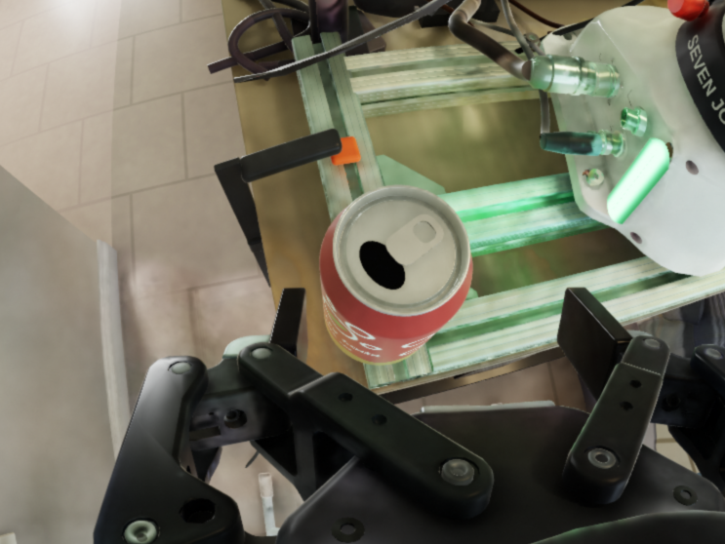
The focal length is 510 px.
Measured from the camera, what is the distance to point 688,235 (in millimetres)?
278

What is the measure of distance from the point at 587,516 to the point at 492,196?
0.282 metres

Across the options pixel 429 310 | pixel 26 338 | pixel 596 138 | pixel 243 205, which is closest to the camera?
pixel 429 310

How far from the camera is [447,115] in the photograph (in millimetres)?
395

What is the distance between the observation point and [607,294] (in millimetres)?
329

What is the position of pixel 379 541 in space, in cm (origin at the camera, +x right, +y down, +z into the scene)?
(0.3, 4.0, 6.8)

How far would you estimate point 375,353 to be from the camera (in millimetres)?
243

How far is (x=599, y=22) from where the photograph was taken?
0.976ft

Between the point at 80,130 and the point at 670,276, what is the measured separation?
148.9 centimetres

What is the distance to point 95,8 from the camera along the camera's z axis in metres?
1.447

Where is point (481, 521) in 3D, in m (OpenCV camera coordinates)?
(0.019, 0.039, 0.072)

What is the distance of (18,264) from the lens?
0.731 meters

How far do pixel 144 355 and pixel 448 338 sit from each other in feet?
3.262

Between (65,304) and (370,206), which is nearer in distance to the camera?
(370,206)

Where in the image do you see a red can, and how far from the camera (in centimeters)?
[397, 274], 19.3 centimeters

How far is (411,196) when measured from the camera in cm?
20.5

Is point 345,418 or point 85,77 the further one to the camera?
point 85,77

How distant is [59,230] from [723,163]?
106.4cm
